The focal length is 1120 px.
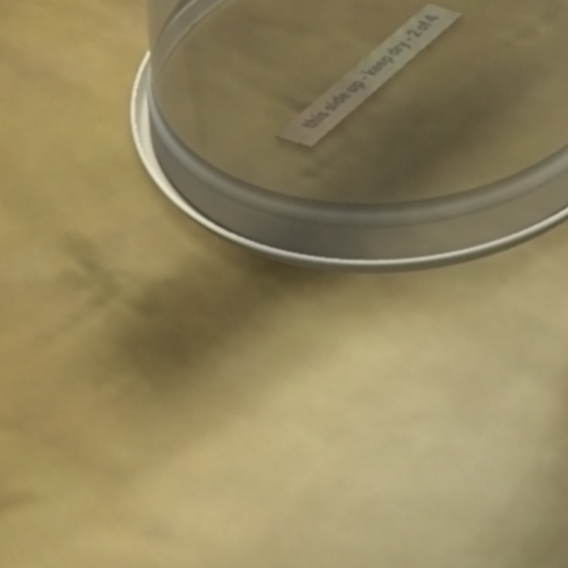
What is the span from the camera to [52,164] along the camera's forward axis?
24.8cm

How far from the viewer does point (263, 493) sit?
0.19 metres

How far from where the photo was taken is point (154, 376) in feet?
0.67

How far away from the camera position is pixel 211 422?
196 mm

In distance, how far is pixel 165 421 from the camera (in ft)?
0.65

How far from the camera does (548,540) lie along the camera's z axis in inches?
6.79

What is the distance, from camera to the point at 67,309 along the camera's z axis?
21.9 cm

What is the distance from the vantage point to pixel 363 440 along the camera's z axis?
0.19 meters

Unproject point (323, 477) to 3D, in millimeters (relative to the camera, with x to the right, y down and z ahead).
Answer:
(7, 31, 186)

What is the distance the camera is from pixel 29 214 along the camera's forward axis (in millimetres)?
238
